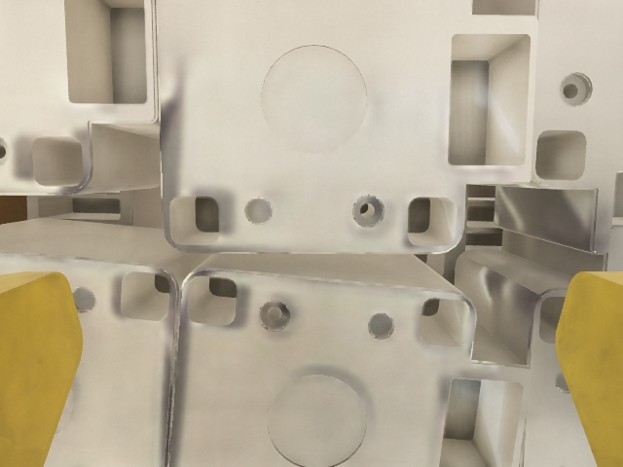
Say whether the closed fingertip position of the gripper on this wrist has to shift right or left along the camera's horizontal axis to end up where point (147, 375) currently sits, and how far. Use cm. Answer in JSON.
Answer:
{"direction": "left", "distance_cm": 3.5}

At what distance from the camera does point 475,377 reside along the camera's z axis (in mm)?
111

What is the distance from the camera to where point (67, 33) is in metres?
0.104

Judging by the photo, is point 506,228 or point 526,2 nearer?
point 526,2

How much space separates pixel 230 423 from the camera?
0.366 feet

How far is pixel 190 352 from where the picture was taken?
11.0 cm

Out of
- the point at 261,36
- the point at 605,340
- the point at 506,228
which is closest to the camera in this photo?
the point at 605,340

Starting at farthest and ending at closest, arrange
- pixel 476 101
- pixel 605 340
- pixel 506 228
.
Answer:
1. pixel 506 228
2. pixel 476 101
3. pixel 605 340

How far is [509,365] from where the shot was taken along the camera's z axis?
0.364 ft

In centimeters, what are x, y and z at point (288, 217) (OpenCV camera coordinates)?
(-0.5, -0.3, 10.7)

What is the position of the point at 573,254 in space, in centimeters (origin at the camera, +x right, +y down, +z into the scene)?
(5.9, 0.5, 12.1)

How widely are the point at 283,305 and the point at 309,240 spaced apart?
0.015 metres

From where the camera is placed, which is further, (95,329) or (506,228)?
(506,228)

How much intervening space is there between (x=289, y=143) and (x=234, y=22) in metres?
0.025

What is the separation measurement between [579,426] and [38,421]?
0.336 feet

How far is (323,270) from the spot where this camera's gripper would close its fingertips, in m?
0.039

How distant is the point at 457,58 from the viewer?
0.125 meters

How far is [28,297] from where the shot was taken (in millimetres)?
66

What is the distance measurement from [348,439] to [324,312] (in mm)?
28

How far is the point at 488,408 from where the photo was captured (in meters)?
0.129

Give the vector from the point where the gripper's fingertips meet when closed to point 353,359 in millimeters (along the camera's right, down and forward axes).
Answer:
(8, 15, 32)

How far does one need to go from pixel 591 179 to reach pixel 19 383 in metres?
0.104

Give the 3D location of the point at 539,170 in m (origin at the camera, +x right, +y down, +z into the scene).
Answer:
(0.054, -0.015, 0.127)

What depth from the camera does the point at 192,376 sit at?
4.34 inches

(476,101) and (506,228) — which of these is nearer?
(476,101)

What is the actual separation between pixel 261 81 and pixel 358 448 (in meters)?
0.078

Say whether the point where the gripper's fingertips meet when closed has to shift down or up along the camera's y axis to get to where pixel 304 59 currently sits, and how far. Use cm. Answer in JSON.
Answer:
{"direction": "up", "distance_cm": 4.5}
